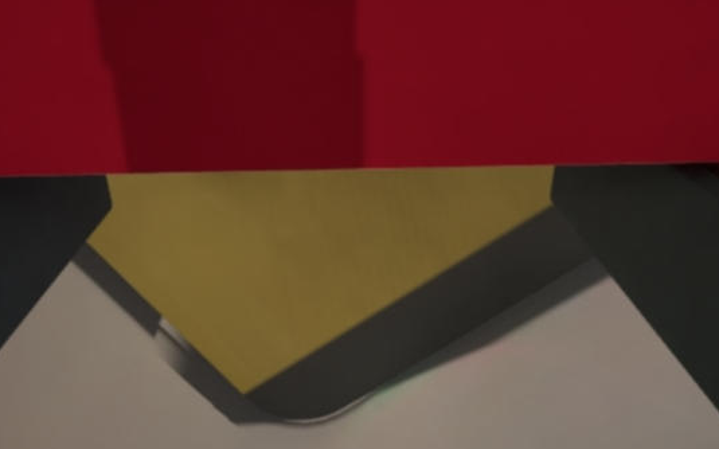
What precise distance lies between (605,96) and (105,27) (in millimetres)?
48

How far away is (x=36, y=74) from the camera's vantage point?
0.055 meters

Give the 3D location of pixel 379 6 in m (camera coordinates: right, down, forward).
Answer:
(0.002, -0.020, 0.054)

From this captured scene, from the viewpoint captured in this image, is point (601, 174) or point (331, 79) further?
point (601, 174)

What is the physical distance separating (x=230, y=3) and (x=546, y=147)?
0.034m

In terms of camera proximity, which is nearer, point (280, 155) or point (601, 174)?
point (280, 155)

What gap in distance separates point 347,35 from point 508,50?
0.051ft

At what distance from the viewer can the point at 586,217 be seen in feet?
0.290

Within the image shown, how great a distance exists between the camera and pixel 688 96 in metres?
0.058

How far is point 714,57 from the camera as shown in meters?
0.057

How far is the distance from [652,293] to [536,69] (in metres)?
0.032

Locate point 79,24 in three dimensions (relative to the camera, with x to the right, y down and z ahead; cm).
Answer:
(-2.6, -1.8, 5.3)

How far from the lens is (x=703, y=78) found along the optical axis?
0.189ft

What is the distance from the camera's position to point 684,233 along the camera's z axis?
6.3 centimetres

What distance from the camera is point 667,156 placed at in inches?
2.38

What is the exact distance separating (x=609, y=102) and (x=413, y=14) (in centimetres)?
2.2

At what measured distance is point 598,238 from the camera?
84mm

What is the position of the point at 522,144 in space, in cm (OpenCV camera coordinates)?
(1.7, -0.8, 5.9)

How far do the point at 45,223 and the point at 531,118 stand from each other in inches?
2.50

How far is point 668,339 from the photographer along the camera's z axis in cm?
6.7

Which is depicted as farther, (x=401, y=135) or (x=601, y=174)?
(x=601, y=174)
